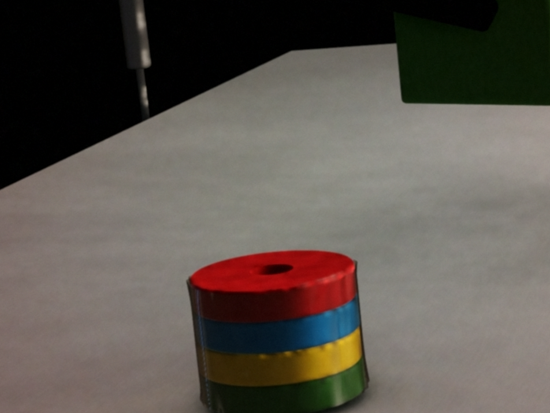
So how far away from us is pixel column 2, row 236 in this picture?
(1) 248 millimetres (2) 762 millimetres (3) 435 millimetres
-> 2
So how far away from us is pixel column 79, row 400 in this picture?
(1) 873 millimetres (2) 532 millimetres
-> 2
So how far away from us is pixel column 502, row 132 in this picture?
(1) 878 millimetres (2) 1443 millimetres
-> 1
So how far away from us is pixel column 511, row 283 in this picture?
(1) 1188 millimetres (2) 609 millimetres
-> 2
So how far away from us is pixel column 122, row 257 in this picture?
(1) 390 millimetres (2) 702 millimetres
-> 2
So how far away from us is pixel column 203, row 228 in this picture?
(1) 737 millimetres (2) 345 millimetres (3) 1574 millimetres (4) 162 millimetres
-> 1
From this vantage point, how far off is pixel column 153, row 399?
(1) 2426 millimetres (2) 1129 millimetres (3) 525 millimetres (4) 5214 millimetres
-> 3
